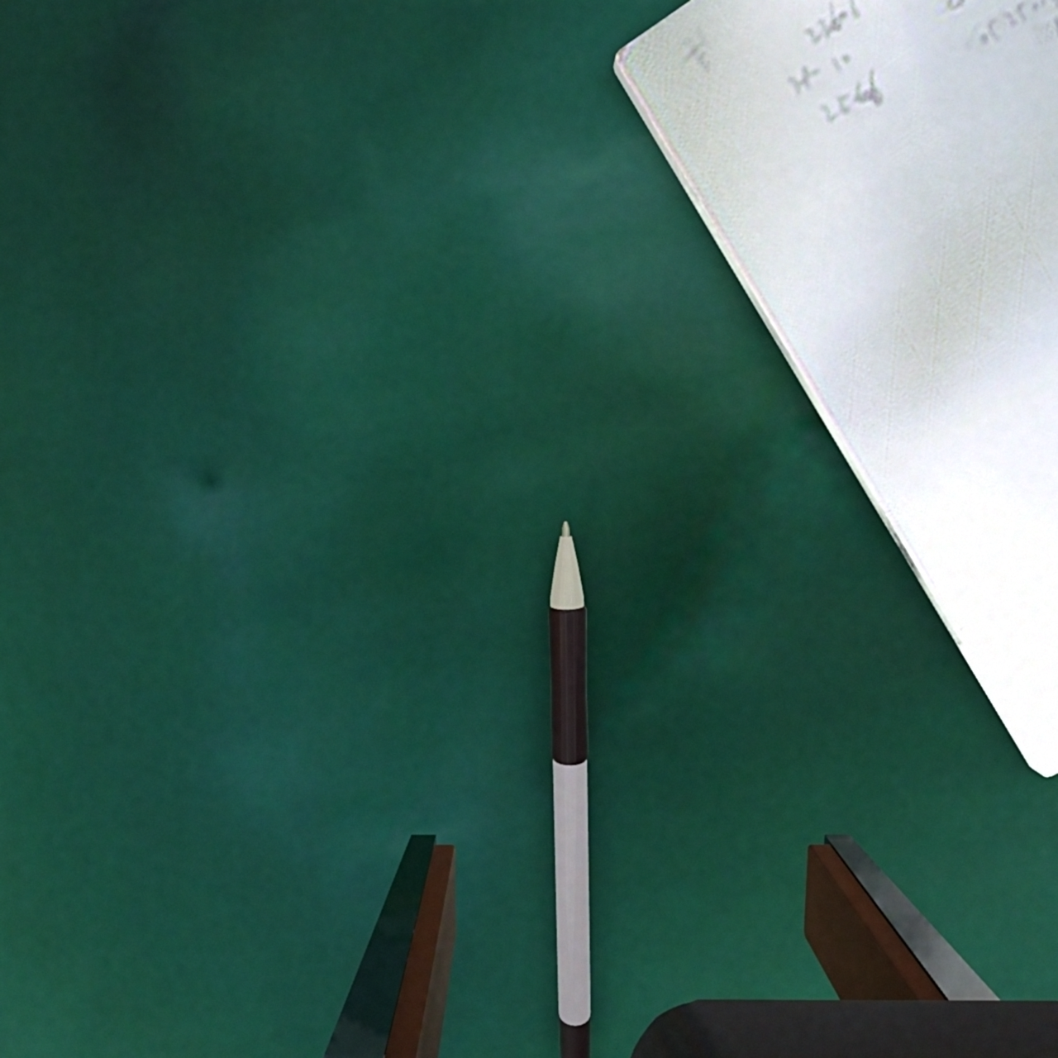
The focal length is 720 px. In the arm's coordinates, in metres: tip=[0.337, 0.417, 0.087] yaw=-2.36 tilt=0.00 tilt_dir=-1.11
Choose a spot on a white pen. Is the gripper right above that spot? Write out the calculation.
White pen: pixel (574, 831)
Spot straight below the gripper: (590, 713)
Error right in the image ≈ -0.004 m
Error up in the image ≈ -0.027 m
Image right, in the arm's axes = (cos(yaw), sin(yaw)) = (cos(-2.36), sin(-2.36)) = (-0.710, -0.704)
Image up, in the arm's axes = (-sin(yaw), cos(yaw)) = (0.704, -0.710)
Move = error right · image right + error up · image up = -0.004 · (-0.710, -0.704) + (-0.027) · (0.704, -0.710) = (-0.016, 0.022) m
Goal = tip + move = (0.337, 0.417) + (-0.016, 0.022) = (0.321, 0.439) m
Distance to move = √((-0.016)² + 0.022²) = 0.027 m
Lined up (within 0.02 m)? 0.027 ≥ 0.02, so no
